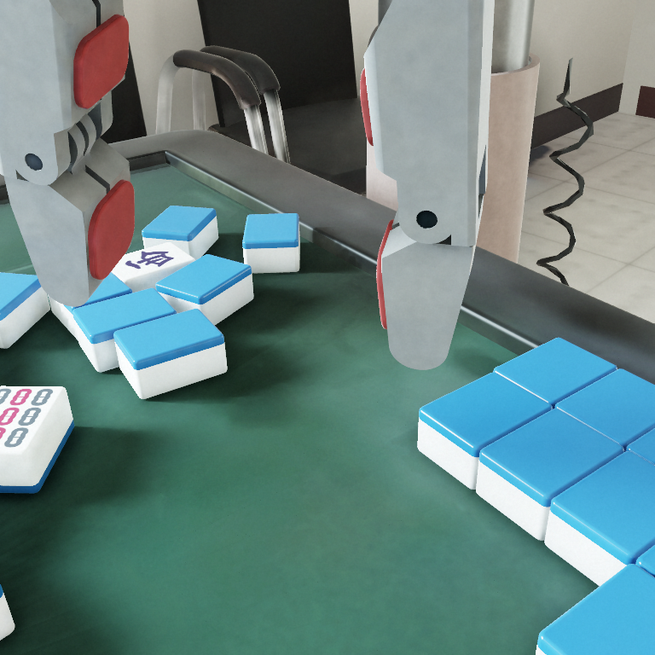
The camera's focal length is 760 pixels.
Question: For this image, determine the depth of the loose tile at (147, 308). Answer in metres. No need to be exact.
Answer: The depth is 0.39 m.

Question: Any idea how far the loose tile at (147, 308) is from the blue tile at (282, 253) (metres)? No need to be exact.
Answer: Somewhere around 0.11 m.

Question: Guess how far the blue tile at (282, 253) is from the lens. Answer in metres. No need to be exact.
Answer: Around 0.47 m.

Question: Which one's nearer, pixel (282, 508) or pixel (354, 182)?
Answer: Pixel (282, 508), it seems.

Question: how far pixel (257, 9) from pixel (244, 633)
Answer in metres. No need to be exact.
Answer: 1.81 m

Question: Guess how far pixel (158, 544) is from the lens. Answer in metres. No need to be exact.
Answer: The camera is 0.28 m from pixel (158, 544).

Question: How far off is pixel (244, 633) from whoever took this picture (metres)? No need to be exact.
Answer: It's roughly 0.25 m from the lens.

Question: Please give distance of pixel (325, 139) from pixel (640, 453). Answer in metres. No need to be exact.
Answer: About 1.48 m, straight-line.

